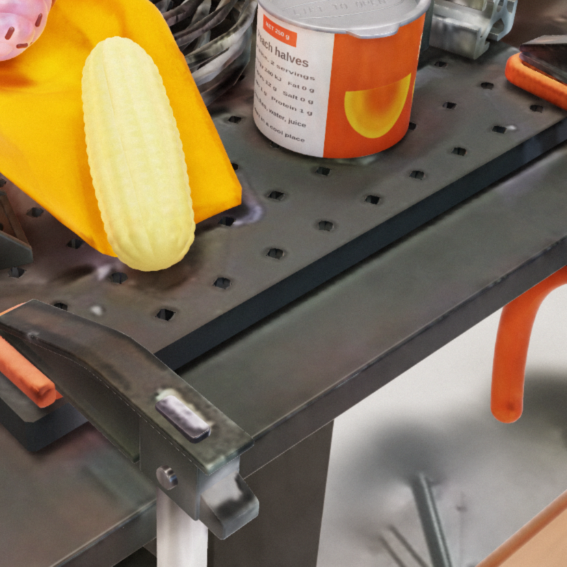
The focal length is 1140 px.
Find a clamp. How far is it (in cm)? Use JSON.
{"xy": [189, 490], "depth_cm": 29.9}
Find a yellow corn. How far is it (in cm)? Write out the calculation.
Position in the image: (126, 113)
Opposite edges: (88, 163), (182, 144)
Size in the image = sqrt((182 - 88)^2 + (163 - 144)^2) = 96 px
Actual size ≈ 3.3 cm
Depth = focal length * actual size / size in the image = 1140 * 3.3 / 96 = 39.2 cm
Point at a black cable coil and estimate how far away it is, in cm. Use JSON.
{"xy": [205, 14], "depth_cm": 49.5}
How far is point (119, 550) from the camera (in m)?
0.333
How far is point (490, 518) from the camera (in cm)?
123.9
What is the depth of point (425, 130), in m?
0.465
